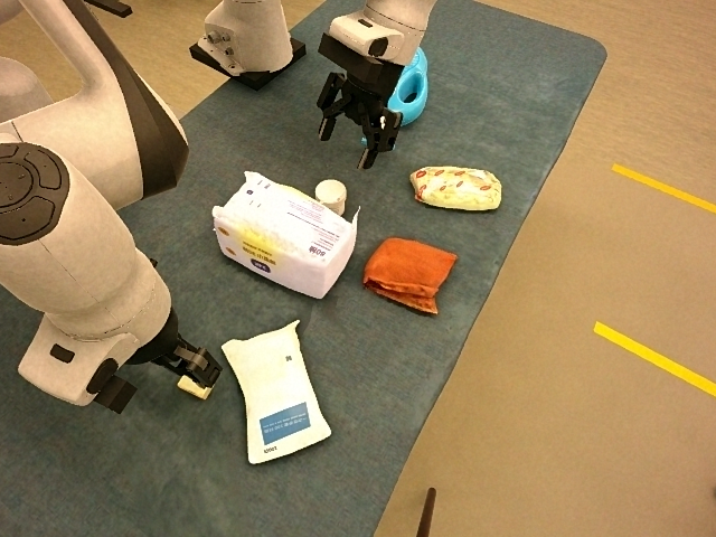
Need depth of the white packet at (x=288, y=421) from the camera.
22 inches
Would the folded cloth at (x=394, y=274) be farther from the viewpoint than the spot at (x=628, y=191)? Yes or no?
no
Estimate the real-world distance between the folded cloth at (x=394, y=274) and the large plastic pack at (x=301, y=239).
6 inches
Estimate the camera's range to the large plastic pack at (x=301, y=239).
24 inches
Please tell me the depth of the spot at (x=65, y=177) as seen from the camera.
10 inches
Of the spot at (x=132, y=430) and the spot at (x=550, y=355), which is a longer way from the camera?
the spot at (x=550, y=355)
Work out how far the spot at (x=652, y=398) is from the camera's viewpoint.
54 inches
